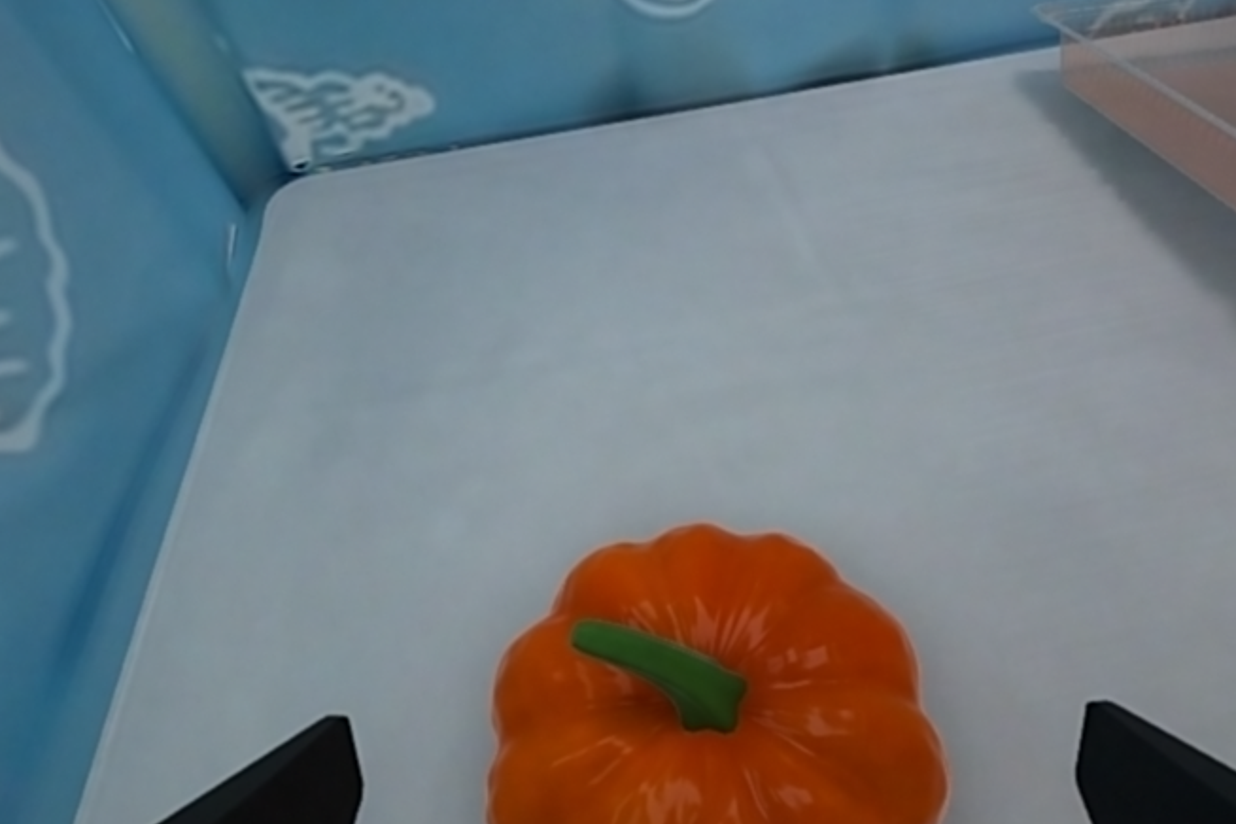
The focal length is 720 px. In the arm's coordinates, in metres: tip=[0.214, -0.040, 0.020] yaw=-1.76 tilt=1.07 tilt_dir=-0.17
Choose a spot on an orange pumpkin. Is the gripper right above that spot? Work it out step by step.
Orange pumpkin: pixel (785, 783)
Spot straight below the gripper: (722, 793)
Gap right in the picture ≈ 0.010 m
Gap up in the picture ≈ 0.001 m
Picture right, in the arm's axes = (cos(yaw), sin(yaw)) = (cos(-1.76), sin(-1.76)) = (-0.188, -0.982)
Picture up, in the arm's axes = (-sin(yaw), cos(yaw)) = (0.982, -0.188)
Move = gap right * picture right + gap up * picture up = 0.010 * (-0.188, -0.982) + 0.001 * (0.982, -0.188) = (-0.001, -0.010) m
Target = tip + move = (0.214, -0.040) + (-0.001, -0.010) = (0.213, -0.050) m
Length of the move = sqrt((-0.001)^2 + (-0.010)^2) = 0.010 m
Lined up (within 0.02 m)? 0.010 < 0.02, so yes
